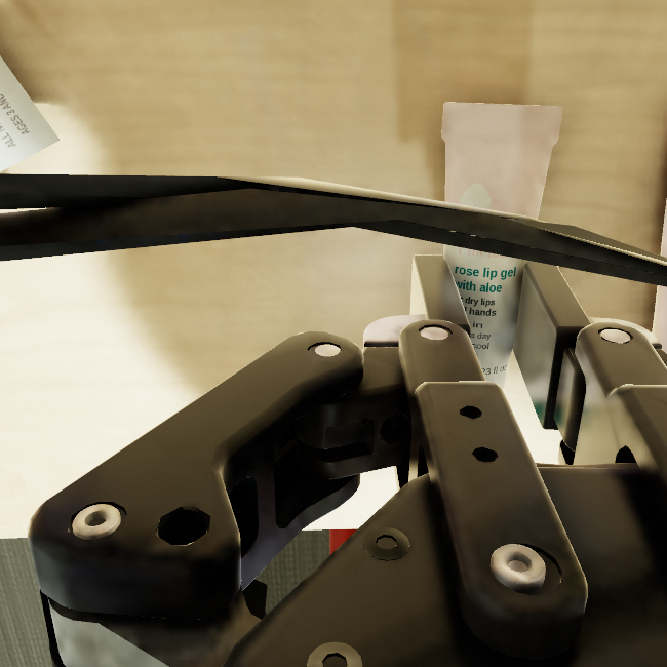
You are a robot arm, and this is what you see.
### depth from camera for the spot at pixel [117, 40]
17.4 cm

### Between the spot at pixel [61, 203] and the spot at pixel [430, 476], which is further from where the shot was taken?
the spot at pixel [430, 476]

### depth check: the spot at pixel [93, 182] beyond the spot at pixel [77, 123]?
no

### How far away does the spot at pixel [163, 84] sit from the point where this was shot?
17.8 cm

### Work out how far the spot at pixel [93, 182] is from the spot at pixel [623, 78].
15.3 cm

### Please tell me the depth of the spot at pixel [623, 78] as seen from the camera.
17.8 cm

